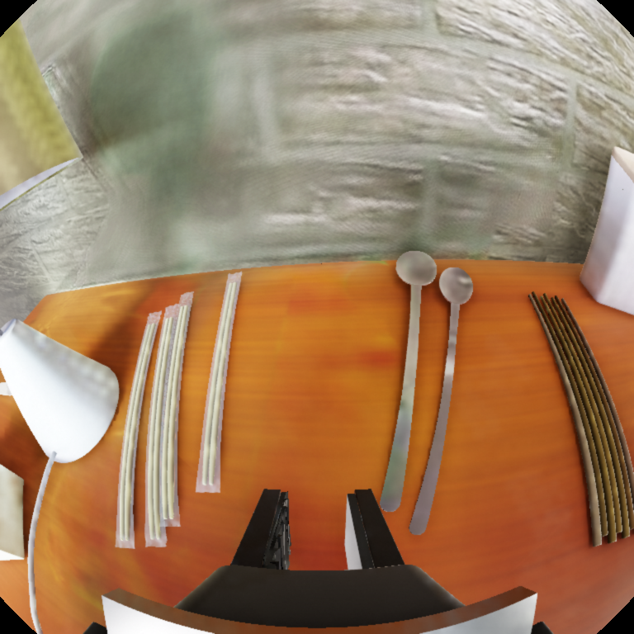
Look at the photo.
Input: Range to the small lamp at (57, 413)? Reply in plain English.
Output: Somewhere near 14 centimetres.
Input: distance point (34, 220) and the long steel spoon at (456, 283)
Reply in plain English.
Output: They're about 60 centimetres apart.
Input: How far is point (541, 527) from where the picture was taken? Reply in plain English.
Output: Somewhere near 10 centimetres.
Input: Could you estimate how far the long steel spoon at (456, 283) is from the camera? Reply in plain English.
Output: Roughly 25 centimetres from the viewpoint.
